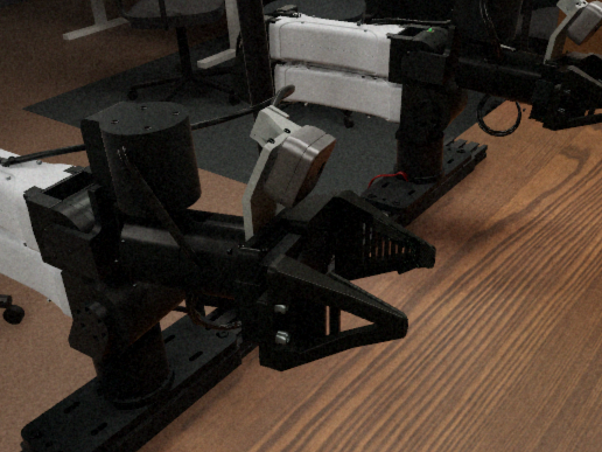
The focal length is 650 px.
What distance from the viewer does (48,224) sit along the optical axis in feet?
1.563

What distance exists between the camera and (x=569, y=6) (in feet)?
2.400

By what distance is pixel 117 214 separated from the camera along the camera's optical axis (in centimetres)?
44.0

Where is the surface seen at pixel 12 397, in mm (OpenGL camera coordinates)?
(-739, -439, -1652)

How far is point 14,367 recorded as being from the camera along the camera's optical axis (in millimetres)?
1749

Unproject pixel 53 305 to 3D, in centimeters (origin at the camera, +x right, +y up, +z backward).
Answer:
(-75.8, -24.2, -197.6)

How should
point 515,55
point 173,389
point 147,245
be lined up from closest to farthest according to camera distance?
point 147,245 → point 173,389 → point 515,55

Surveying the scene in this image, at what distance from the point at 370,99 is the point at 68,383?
121.9cm

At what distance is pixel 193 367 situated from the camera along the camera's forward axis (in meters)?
0.599

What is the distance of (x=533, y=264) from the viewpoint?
0.763 m

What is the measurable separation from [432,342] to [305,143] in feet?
1.167

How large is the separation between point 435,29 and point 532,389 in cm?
45.8

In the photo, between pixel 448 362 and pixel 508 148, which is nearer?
pixel 448 362

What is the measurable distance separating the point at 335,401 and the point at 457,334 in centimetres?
15.4

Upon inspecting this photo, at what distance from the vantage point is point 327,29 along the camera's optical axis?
2.803 feet

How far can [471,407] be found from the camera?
584 millimetres

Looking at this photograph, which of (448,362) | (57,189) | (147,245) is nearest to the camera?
(147,245)

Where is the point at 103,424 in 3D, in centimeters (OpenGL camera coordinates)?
(-16.7, -16.8, -54.8)

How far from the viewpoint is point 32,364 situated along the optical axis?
5.752ft

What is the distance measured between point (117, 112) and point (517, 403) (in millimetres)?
422

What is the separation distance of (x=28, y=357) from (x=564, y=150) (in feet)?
4.810

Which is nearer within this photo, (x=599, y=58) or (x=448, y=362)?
(x=448, y=362)
